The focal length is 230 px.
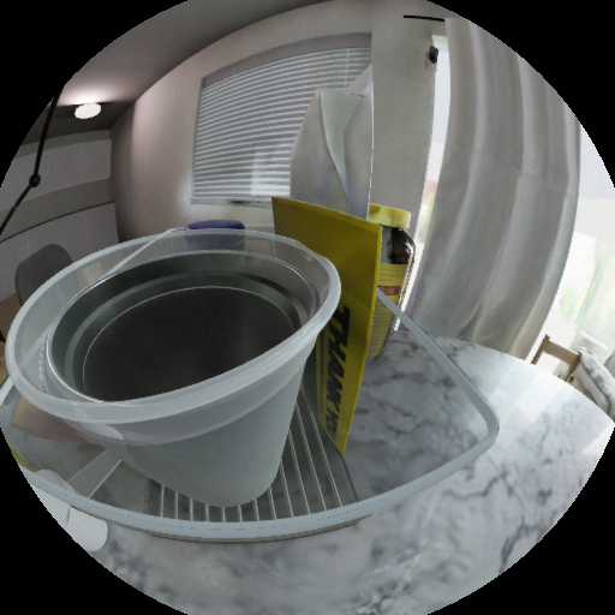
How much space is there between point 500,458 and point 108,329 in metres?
0.303

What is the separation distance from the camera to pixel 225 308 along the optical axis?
12.0 centimetres

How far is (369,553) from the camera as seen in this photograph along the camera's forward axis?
0.252 ft

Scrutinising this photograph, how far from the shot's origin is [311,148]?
0.301 ft

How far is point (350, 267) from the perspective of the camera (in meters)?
0.066

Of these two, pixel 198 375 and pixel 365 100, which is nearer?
pixel 365 100

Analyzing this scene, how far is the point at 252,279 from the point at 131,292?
0.210 feet

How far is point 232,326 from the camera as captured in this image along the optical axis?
124mm

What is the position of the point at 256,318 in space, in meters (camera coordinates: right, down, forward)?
(-0.027, 0.006, 0.117)

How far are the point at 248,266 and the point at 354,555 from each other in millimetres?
185

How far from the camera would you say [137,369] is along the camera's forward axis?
94mm

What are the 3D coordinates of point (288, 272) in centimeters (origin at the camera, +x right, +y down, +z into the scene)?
(-0.8, -1.5, 9.5)

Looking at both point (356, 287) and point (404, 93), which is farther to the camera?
point (404, 93)

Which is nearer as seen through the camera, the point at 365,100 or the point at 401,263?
the point at 365,100

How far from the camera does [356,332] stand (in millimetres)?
74

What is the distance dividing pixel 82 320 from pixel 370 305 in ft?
0.364

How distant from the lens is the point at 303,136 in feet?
0.313
